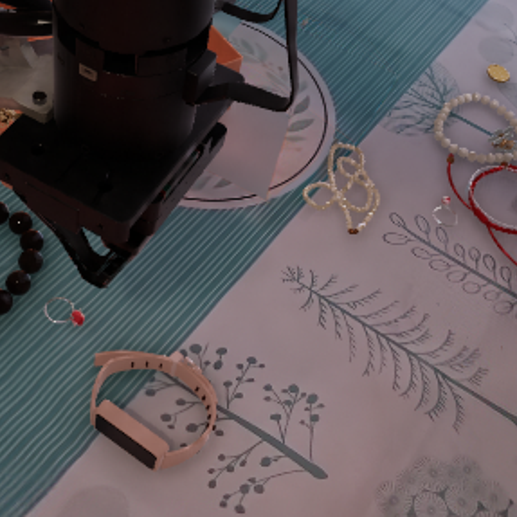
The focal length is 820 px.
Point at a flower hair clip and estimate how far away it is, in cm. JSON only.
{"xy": [507, 145], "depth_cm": 64.2}
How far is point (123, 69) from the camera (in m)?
0.285
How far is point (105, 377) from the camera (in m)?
0.472
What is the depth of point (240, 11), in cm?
52.0
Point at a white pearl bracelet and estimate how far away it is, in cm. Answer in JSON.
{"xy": [496, 157], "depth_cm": 62.9}
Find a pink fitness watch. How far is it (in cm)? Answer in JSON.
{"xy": [116, 420], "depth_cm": 43.7}
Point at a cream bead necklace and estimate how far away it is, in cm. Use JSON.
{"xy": [334, 190], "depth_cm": 58.7}
